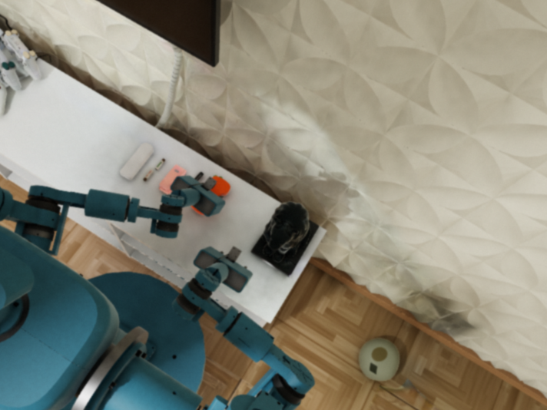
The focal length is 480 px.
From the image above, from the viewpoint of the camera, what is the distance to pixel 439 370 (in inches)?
76.42

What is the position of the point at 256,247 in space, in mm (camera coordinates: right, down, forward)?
(-52, 129, 1449)

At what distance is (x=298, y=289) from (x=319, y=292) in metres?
0.088

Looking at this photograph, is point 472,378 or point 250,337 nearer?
point 250,337

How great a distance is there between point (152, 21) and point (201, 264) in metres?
0.578

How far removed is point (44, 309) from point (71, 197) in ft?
1.705

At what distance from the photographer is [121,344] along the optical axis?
687mm

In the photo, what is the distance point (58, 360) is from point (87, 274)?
4.420ft

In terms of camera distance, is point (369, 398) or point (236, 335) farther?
point (369, 398)

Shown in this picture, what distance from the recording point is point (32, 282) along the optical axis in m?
0.533

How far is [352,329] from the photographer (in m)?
1.956

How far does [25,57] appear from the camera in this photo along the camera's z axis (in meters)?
1.478

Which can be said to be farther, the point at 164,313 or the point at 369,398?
the point at 369,398

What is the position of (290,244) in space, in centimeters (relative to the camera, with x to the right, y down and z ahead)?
(4.5, 10.4, 125.6)

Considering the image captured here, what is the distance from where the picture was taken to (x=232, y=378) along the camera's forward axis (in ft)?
6.008

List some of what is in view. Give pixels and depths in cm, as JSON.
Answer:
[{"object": "pale green rounded ornament", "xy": [372, 353], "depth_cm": 184.9}, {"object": "white game controller", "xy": [11, 80], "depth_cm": 149.2}, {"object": "spiral cable cover", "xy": [179, 51], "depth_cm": 121.5}, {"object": "black statue", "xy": [286, 221], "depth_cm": 119.9}]

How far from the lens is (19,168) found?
5.627 ft

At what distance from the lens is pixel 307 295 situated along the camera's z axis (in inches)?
78.11
